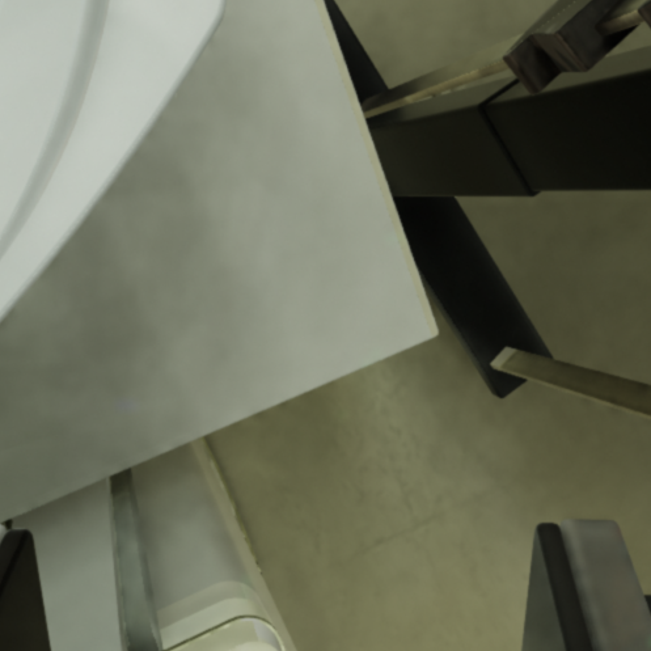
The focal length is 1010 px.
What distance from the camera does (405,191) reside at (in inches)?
40.16

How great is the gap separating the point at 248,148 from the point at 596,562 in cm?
34.2

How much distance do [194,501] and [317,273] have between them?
0.345ft

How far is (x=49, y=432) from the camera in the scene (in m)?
0.400

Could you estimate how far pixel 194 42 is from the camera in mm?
151

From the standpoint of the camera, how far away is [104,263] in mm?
397

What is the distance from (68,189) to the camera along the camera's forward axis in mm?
145

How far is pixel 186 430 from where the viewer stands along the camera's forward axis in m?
0.413

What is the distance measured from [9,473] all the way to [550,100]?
0.400 meters

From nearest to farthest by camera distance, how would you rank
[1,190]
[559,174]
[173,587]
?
[1,190] → [173,587] → [559,174]

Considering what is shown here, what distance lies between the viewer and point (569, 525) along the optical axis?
82 millimetres

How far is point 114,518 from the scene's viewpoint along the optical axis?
16.12 inches

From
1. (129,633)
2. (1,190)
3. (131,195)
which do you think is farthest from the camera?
(131,195)

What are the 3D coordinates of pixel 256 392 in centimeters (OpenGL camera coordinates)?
(-2.9, -2.7, -41.7)

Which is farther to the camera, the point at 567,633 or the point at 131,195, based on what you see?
the point at 131,195

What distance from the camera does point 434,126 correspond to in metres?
0.828

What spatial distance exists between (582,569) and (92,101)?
0.100 metres

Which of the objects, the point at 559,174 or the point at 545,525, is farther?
the point at 559,174

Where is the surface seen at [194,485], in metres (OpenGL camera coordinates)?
(-0.056, -0.068, -0.431)

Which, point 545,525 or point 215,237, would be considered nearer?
point 545,525

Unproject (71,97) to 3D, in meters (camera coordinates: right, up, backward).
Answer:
(-0.035, 0.032, -0.142)

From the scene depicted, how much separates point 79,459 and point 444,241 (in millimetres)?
756

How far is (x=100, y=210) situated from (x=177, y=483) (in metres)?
0.123
